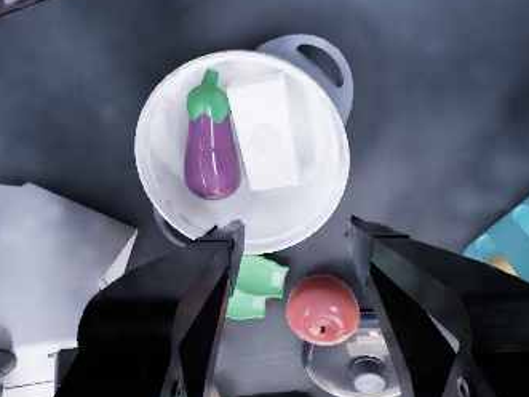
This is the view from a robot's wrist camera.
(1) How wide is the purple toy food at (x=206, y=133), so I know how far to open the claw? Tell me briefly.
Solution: Around 2.9 cm, I'd say.
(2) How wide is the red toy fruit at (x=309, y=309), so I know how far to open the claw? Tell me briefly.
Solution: Around 5.4 cm, I'd say.
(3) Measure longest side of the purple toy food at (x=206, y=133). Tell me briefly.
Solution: That's around 7.9 cm.
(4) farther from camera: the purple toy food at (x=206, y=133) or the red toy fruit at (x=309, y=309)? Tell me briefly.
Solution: The red toy fruit, it's more distant.
